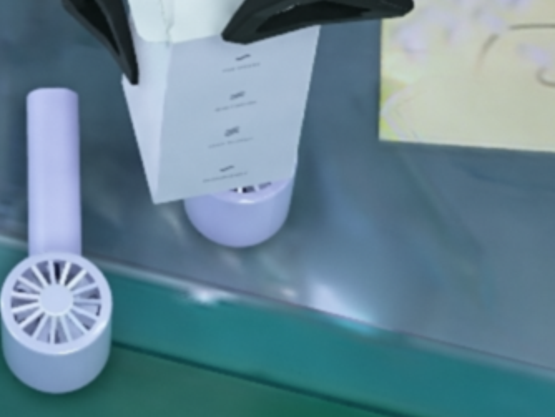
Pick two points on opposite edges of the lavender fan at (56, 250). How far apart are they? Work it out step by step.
True span: about 16.1 cm
Opposite edges: (56, 88), (56, 393)
Span in the image = 393 - 88 = 305 px
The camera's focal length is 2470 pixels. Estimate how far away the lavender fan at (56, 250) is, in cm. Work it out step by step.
Depth = focal length * true span / span in the image = 2470 * 16.1 / 305 = 130.4 cm
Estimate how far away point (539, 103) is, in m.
1.346
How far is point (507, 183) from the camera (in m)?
1.326
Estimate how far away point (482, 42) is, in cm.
136.7
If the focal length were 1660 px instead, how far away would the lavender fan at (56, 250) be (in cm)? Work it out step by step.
Depth = focal length * true span / span in the image = 1660 * 16.1 / 305 = 87.6 cm
